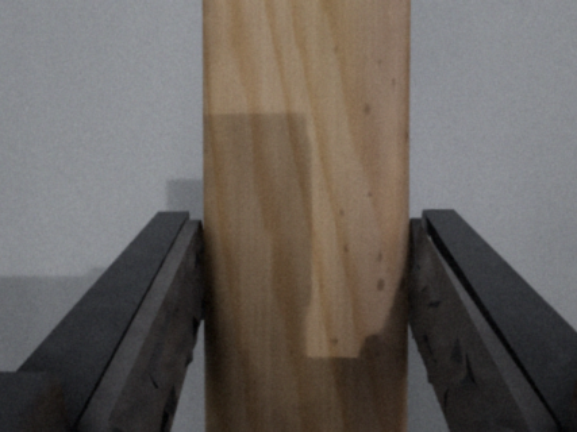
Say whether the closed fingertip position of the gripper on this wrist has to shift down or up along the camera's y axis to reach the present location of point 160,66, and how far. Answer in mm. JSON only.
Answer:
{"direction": "up", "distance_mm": 59}

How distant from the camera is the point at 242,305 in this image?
0.065 m

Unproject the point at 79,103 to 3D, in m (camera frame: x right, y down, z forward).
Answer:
(-0.074, -0.040, 0.174)

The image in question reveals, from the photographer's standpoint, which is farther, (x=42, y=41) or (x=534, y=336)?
(x=42, y=41)

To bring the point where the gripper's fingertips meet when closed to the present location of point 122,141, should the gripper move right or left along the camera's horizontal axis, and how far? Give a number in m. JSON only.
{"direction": "left", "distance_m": 0.061}

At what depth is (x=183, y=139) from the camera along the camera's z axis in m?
0.174

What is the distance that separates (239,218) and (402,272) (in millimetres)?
23

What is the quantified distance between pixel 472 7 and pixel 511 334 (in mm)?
158

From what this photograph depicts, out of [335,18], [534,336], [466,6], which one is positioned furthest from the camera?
[466,6]

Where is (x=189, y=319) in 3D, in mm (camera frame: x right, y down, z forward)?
(-12, 13, 61)

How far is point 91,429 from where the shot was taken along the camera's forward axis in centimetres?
3.4

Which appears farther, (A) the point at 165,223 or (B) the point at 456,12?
(B) the point at 456,12

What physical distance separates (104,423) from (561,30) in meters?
0.189

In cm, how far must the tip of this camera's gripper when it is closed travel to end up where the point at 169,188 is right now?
11.3

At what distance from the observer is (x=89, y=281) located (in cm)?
17.6

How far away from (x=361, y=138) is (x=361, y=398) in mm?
35

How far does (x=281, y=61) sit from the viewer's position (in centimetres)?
6.4

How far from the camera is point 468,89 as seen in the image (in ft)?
0.560

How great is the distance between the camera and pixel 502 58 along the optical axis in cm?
17.0

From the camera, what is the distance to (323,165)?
0.064 m

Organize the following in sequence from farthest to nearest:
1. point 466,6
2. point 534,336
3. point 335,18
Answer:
point 466,6, point 335,18, point 534,336

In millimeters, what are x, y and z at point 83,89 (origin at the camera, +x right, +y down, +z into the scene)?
(-72, -45, 174)

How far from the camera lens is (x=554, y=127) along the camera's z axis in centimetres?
17.0

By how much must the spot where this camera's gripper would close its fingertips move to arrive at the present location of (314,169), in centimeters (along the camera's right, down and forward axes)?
(0.1, -1.3, -0.8)

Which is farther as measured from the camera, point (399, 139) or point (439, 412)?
point (439, 412)

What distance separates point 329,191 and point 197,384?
0.135 m
